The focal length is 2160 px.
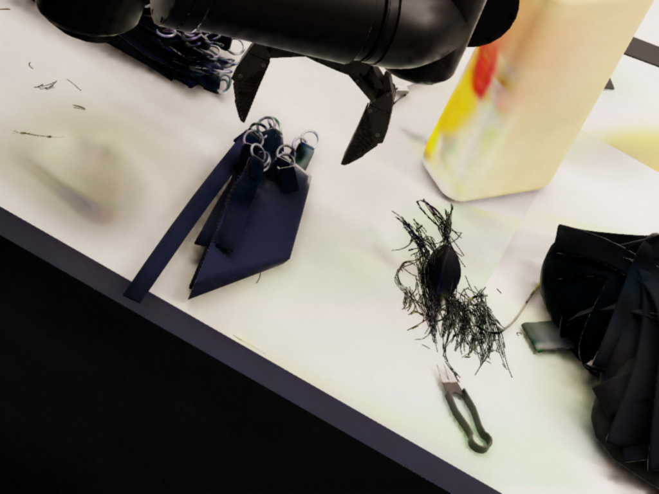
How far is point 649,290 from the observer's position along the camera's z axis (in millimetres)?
2186

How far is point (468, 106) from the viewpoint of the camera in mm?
2278

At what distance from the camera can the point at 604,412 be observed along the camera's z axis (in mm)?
2153

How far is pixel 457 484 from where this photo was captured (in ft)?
6.86

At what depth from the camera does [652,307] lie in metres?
2.18

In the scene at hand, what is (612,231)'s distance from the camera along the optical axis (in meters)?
2.40

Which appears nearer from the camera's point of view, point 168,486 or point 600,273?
point 600,273

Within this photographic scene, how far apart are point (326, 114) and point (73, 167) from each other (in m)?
0.33

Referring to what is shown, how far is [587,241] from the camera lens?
7.381 feet

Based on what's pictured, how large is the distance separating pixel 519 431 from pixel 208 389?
98.2cm

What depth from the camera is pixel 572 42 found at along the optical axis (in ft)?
7.23

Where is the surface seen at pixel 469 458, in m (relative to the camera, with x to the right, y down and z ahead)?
(0.136, 0.206, 2.093)

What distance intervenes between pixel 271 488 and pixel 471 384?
2.812ft

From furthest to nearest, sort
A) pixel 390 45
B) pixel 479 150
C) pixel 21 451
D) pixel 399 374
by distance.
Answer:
pixel 21 451 > pixel 479 150 > pixel 399 374 > pixel 390 45

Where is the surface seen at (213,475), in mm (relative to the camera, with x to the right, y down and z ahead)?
(-158, 313, 2950)

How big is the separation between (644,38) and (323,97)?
1.640 ft

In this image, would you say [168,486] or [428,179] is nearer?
[428,179]

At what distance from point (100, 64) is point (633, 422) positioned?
684mm

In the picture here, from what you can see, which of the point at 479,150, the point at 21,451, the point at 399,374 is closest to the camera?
the point at 399,374

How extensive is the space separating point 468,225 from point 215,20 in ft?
2.21

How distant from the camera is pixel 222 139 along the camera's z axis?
2.29 meters

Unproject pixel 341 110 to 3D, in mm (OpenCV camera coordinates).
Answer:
(13, -152, 2391)

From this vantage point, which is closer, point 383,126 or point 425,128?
point 383,126
